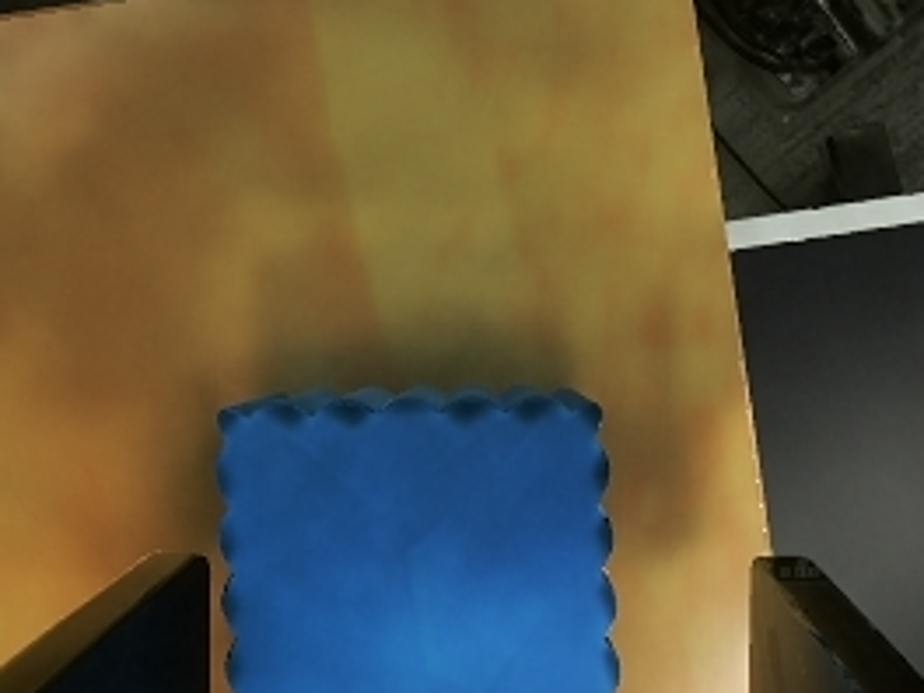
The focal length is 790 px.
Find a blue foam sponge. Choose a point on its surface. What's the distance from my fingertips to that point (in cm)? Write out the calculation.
Where the fingertips would meet: pixel (481, 610), depth ~ 10.7 cm
Blue foam sponge: pixel (341, 544), depth ~ 9.3 cm
Ahead = object depth - fingertip depth = 9.3 - 10.7 = -1.4 cm
Right of the fingertips ~ -1.6 cm
Down from the fingertips ~ -1.4 cm
Distance = sqrt(ahead**2 + right**2 + down**2) = sqrt((-1.4)**2 + (-1.6)**2 + (-1.4)**2) = 2.5 cm
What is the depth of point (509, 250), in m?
0.118
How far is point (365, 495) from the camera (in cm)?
9.3
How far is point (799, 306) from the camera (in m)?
0.329
